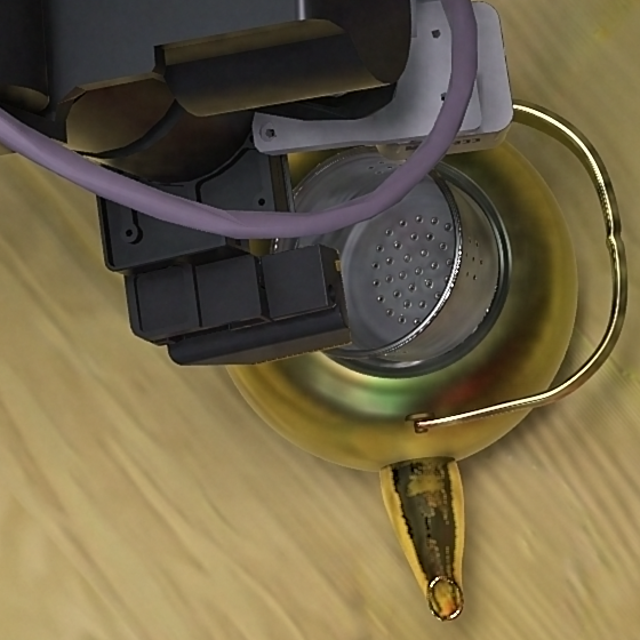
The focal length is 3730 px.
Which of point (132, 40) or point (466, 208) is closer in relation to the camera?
point (132, 40)

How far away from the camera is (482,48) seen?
44.77 inches

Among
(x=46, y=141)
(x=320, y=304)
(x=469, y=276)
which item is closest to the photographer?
(x=46, y=141)

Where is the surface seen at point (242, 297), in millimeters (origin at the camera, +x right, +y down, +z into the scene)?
(-24, -7, 1156)

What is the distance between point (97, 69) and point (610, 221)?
321 mm

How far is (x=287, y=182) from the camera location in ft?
3.760

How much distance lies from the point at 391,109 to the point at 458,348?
0.187m

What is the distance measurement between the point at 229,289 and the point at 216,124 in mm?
63

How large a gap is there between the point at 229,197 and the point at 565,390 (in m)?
0.194

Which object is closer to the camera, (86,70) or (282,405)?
(86,70)

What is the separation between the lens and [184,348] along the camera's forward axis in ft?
3.873

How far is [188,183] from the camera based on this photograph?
1.146 meters

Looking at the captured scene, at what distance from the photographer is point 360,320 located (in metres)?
1.319

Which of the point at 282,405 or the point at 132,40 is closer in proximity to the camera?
the point at 132,40

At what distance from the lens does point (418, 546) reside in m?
1.298

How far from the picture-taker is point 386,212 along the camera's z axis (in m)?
1.321

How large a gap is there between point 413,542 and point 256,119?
22.2 centimetres

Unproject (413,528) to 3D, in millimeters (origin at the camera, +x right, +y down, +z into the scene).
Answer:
(33, 73, 1303)

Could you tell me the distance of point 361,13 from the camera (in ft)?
3.382

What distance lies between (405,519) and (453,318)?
0.078 metres

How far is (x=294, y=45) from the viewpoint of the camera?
1026 millimetres

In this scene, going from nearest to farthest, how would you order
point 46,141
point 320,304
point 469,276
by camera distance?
1. point 46,141
2. point 320,304
3. point 469,276

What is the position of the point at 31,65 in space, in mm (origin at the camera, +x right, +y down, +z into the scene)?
(-77, -68, 995)
